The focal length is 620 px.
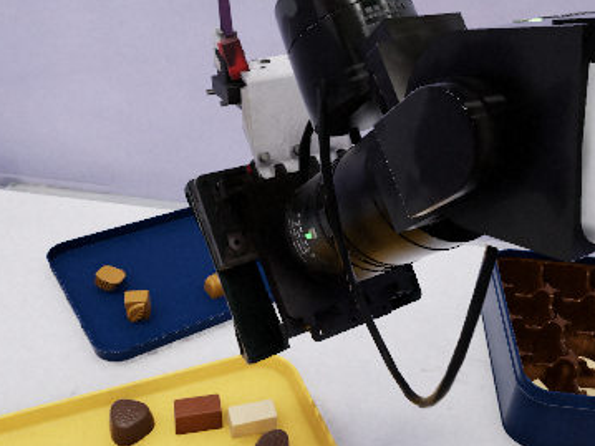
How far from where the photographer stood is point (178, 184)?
2.561 feet

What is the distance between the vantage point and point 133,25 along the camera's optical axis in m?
0.683

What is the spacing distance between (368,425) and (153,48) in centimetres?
46.4

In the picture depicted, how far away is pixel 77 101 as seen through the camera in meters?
0.746

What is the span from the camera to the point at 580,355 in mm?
523

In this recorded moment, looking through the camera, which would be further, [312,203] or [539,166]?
[312,203]

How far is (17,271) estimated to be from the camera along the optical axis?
634mm

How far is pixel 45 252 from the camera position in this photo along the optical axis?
662 millimetres

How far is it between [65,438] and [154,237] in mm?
268

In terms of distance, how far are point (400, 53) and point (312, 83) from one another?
4.3cm

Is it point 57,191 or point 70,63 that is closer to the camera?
point 70,63

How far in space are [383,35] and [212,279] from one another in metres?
0.417

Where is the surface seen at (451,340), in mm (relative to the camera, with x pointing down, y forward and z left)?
(108, 563, -142)

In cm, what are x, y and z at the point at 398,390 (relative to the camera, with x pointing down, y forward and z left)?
(13.9, 51.1, -8.4)

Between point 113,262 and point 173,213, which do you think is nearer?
point 113,262

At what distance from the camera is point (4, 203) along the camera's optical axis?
0.744 metres

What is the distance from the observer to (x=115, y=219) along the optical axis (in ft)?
2.364
